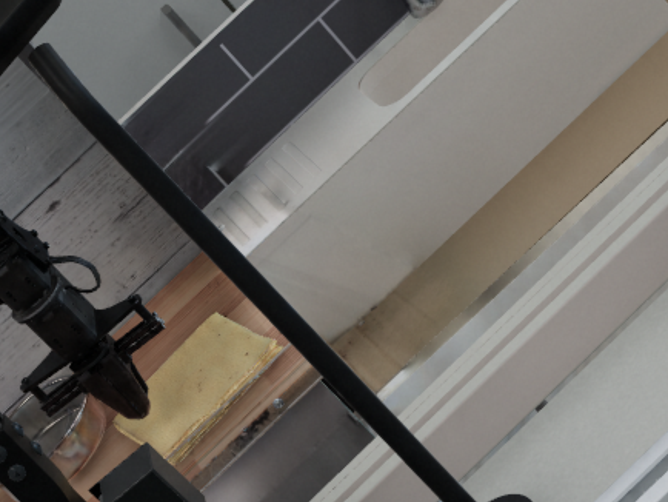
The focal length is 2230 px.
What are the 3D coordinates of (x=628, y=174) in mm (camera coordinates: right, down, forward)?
(196, -51, 1485)

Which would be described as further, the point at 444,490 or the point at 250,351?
the point at 250,351

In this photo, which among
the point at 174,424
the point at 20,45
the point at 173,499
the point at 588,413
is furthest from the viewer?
the point at 174,424

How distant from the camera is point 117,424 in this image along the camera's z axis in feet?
4.94

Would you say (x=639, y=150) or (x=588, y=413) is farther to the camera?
(x=639, y=150)

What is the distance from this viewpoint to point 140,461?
45.78 inches

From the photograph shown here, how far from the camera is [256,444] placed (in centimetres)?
144.0

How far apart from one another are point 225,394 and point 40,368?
0.12 metres

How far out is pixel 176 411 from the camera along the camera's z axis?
4.823 ft

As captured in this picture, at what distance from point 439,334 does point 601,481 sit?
0.958 ft

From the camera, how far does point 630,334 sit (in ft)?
4.25

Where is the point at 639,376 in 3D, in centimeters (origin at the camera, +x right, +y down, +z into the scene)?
(17.3, 7.1, 126.3)

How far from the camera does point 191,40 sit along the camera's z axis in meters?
2.13

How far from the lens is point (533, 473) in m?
1.26

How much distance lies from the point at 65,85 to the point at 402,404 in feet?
1.59

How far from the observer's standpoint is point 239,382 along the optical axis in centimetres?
143.8

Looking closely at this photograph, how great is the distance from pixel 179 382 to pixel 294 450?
0.328ft

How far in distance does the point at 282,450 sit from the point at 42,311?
0.18 meters

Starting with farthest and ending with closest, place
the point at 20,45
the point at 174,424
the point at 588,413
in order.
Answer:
the point at 174,424 > the point at 588,413 > the point at 20,45

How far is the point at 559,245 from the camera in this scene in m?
1.49

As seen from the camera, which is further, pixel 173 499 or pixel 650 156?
pixel 650 156

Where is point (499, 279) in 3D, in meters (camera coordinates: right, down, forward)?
(0.111, 0.019, 1.494)

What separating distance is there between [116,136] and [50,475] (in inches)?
7.46
